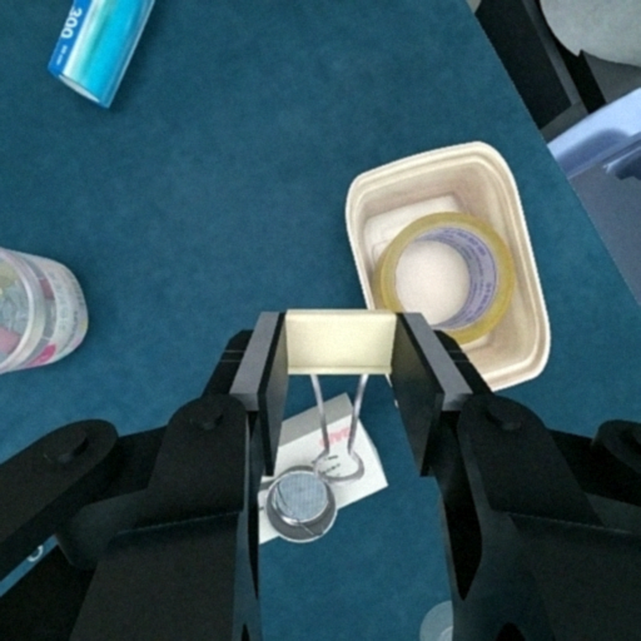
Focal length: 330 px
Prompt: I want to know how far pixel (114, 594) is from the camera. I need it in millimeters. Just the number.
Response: 27

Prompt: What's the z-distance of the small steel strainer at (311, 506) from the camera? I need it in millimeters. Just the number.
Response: 243

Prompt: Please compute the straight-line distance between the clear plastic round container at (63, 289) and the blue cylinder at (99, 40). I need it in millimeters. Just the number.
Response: 193

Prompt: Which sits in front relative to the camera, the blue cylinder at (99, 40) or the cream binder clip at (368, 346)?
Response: cream binder clip

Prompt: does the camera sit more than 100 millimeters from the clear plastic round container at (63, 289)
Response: yes

